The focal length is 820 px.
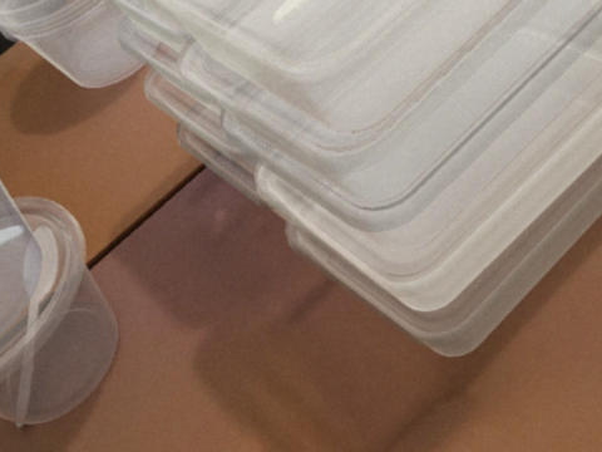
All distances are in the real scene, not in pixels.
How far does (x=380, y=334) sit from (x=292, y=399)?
5.1 cm

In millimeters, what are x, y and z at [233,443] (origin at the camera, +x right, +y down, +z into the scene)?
(-31, 101, 381)

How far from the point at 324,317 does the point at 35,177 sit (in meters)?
0.278

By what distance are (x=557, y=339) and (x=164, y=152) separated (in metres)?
0.294

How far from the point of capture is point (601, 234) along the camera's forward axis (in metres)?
0.372

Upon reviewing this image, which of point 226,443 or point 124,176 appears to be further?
point 124,176

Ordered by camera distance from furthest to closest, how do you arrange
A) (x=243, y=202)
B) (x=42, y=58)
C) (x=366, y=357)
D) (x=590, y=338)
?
(x=42, y=58) > (x=243, y=202) > (x=366, y=357) > (x=590, y=338)

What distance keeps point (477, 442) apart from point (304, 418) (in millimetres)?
81

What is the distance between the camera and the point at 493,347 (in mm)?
358

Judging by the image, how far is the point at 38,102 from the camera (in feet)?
2.114

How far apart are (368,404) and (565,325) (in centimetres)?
9.3

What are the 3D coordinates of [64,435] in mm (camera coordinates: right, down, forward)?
(-122, 108, 425)

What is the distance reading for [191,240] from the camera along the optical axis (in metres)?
0.477

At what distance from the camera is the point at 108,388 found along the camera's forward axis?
1.418ft

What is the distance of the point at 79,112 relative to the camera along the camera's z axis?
2.007ft

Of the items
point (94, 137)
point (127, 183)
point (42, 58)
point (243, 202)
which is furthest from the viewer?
point (42, 58)

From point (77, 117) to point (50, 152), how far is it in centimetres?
3.5

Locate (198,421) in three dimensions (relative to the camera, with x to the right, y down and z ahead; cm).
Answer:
(-4.9, 9.4, 39.7)

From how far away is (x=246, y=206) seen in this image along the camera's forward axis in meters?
0.476

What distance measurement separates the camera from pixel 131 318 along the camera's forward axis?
0.457 meters

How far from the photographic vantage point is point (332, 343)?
39.3 centimetres

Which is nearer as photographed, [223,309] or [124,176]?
[223,309]

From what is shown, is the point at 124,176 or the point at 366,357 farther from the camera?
the point at 124,176
